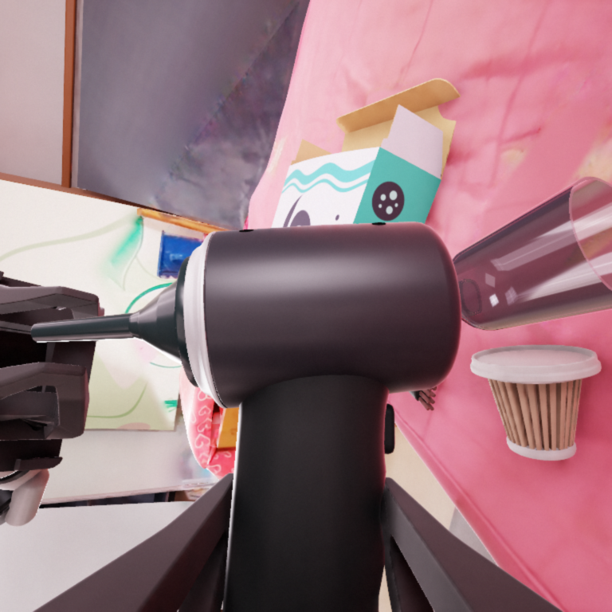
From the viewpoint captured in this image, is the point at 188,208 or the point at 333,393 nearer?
the point at 333,393

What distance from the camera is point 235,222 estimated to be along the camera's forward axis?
72.8 cm

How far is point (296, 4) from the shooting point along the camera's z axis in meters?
0.593

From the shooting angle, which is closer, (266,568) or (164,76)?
(266,568)

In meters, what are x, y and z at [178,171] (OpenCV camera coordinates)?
(-0.256, -0.269, 0.702)

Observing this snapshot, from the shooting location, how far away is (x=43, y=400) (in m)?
0.168

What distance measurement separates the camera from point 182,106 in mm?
664

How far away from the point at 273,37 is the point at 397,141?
0.533 m

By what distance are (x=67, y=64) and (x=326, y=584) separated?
94.8cm

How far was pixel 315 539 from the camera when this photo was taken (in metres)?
0.082

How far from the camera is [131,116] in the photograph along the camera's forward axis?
68.1cm

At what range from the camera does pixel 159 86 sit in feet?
2.162

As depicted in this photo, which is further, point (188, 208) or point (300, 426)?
point (188, 208)

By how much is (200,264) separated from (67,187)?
0.886m

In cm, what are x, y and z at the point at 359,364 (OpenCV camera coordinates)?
(1.4, 1.5, 9.0)

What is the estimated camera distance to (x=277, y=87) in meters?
0.629

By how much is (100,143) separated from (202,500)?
0.827m
